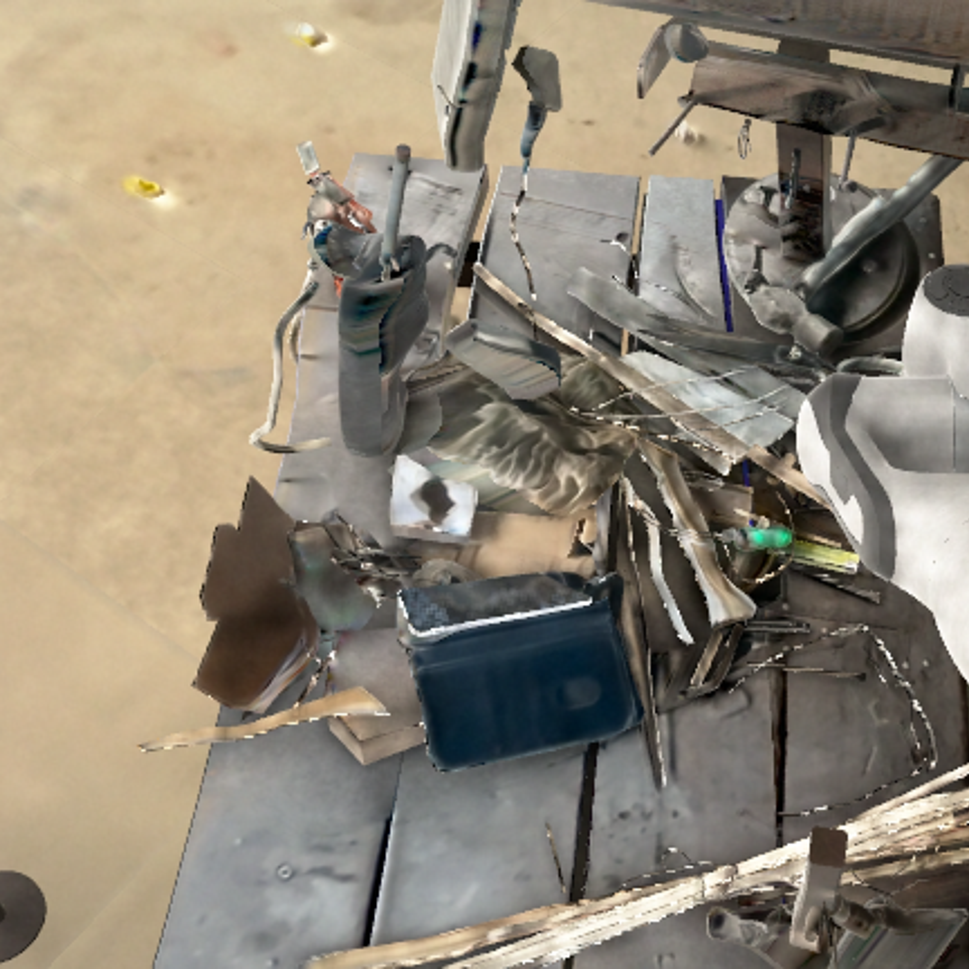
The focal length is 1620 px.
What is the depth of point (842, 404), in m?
1.203
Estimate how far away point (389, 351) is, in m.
1.349
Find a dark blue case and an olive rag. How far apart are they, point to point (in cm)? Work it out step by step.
Dark blue case: at (528, 676), depth ≈ 131.1 cm
Olive rag: at (503, 434), depth ≈ 143.5 cm
Offset across the image ≈ 20.3 cm
Depth offset = 143.5 - 131.1 = 12.4 cm
Distance = sqrt(offset across the image^2 + depth offset^2) = sqrt(20.3^2 + 12.4^2) = 23.8 cm
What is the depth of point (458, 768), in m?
1.270
